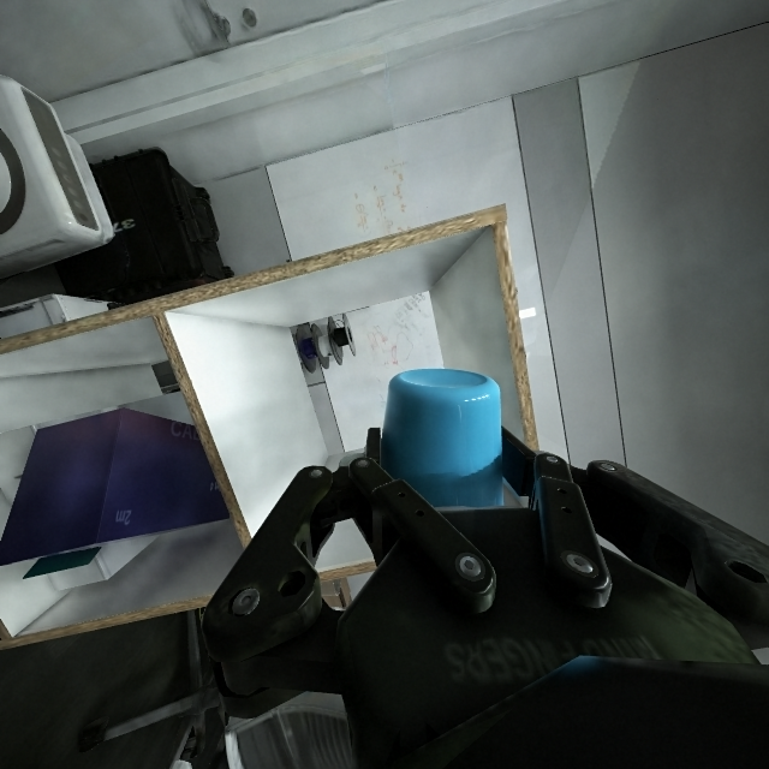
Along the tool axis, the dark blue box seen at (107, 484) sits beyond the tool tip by 79 mm.
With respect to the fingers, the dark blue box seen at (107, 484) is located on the left.
